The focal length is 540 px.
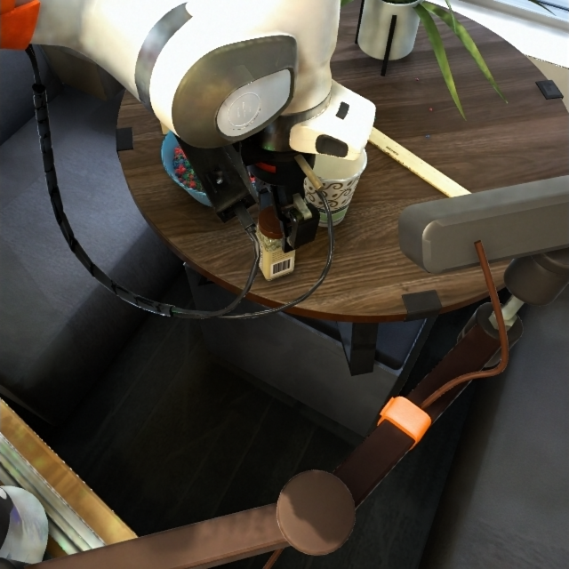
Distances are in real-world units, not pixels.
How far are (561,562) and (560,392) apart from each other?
381 mm

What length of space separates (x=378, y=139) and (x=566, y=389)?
856mm

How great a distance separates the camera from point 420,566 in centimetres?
140.6

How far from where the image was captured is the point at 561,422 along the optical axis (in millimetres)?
1272

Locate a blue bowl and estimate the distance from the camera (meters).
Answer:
(167,143), 0.772 meters

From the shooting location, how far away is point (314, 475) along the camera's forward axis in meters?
0.271

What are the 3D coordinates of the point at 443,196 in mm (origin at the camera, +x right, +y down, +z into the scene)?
(242, -133, 815)

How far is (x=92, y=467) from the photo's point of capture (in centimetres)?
160.1

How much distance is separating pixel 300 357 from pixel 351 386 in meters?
0.146

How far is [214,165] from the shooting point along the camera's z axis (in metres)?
0.495

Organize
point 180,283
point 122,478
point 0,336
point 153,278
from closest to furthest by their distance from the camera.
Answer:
point 0,336 < point 122,478 < point 153,278 < point 180,283

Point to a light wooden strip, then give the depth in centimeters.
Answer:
(441, 182), 82.5 centimeters

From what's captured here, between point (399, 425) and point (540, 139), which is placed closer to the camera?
point (399, 425)

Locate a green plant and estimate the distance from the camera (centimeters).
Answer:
(395,28), 89.2 centimeters

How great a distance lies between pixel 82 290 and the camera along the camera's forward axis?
4.664 feet

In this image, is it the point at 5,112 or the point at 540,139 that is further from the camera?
the point at 5,112

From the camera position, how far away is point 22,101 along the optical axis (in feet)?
5.520

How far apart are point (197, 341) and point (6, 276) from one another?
628 millimetres

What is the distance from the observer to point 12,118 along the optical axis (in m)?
1.671

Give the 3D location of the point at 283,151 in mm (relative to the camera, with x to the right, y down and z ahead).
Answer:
(-1, -128, 516)
